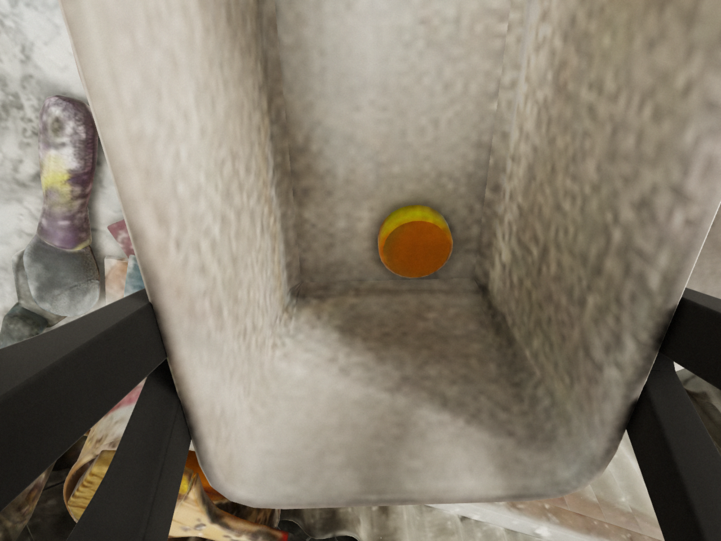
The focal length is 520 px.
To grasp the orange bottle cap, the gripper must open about 0.018 m.
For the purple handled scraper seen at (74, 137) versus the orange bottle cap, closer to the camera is the orange bottle cap.
